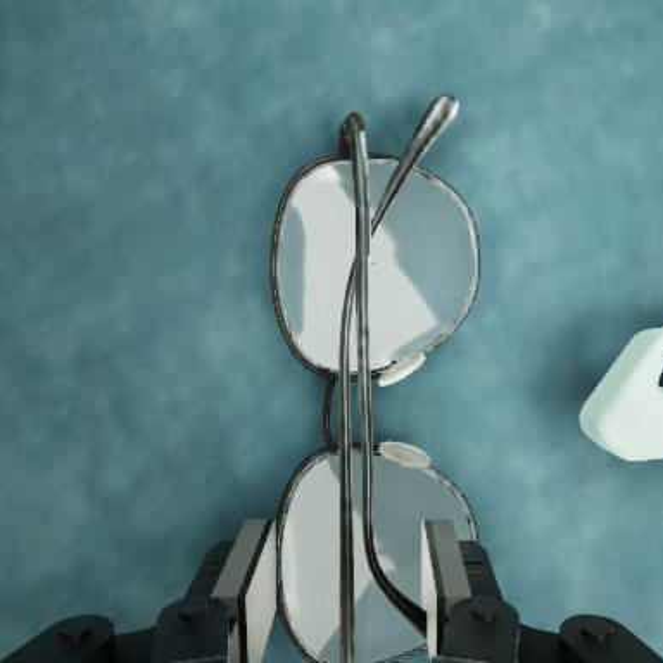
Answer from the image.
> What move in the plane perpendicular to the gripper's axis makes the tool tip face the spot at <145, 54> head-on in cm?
4.8 cm to the left, 11.7 cm up
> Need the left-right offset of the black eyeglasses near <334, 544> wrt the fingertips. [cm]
0.4 cm to the left
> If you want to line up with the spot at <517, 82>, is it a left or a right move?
Right
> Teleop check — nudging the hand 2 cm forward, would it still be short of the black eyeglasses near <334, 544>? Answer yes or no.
No
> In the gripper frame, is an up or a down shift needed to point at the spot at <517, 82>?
Up
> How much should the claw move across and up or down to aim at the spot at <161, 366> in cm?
4.5 cm to the left, 4.4 cm up
